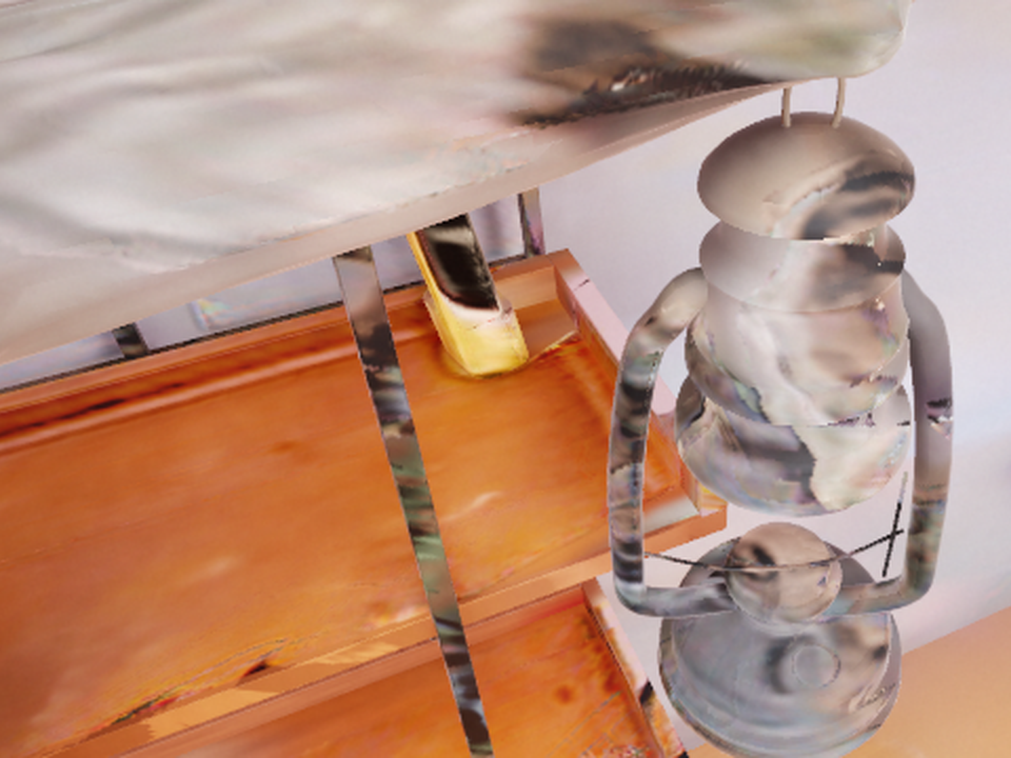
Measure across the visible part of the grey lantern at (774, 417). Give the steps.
Physical size: about 14.7 cm
Opposite edges: (610, 417), (954, 417)
Apparent size = 954 - 610 = 344 px
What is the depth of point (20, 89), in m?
0.180
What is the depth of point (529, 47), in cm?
20.7
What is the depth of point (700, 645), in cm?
48.8
